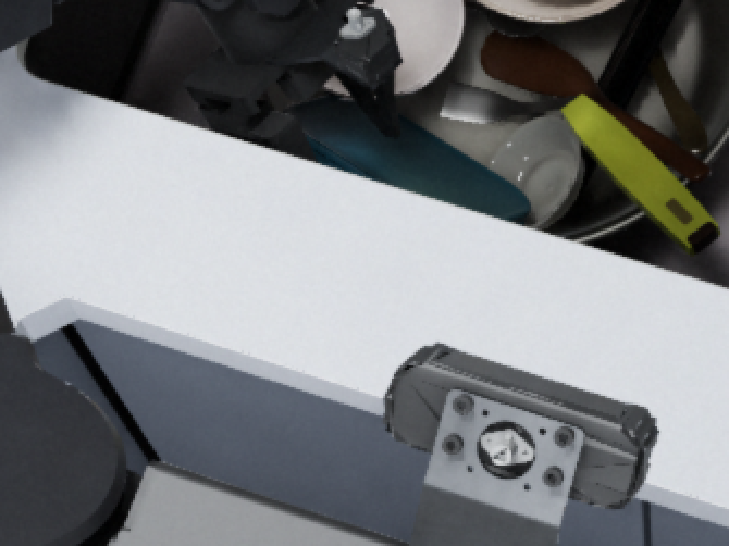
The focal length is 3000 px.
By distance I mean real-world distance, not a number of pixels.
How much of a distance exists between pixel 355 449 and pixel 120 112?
29.3 centimetres

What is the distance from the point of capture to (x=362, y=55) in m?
1.577

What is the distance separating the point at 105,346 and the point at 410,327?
0.907 feet

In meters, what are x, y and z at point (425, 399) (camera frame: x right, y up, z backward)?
(0.021, -0.044, -1.052)

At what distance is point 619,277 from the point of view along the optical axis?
1.562m

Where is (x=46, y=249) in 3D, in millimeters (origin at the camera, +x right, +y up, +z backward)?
(-170, 13, -1598)

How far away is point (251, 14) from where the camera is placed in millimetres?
1626

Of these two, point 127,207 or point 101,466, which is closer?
point 101,466

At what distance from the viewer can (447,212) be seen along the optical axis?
5.192 feet

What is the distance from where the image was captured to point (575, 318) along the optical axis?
155.7 cm

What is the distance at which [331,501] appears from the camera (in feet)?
6.482

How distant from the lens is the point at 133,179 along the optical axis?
1.606 m

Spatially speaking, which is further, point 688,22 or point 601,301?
point 688,22

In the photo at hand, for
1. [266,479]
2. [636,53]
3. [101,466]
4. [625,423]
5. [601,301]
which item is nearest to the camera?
[625,423]

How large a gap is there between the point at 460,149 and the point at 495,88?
0.044 metres

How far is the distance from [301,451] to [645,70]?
322 millimetres

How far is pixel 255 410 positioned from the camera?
179.5 cm

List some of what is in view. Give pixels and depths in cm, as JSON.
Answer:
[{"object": "olive brown utensil", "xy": [688, 116], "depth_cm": 171.5}, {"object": "black chopstick", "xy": [636, 79], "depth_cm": 176.4}, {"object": "green handled spatula", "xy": [675, 216], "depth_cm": 167.6}]
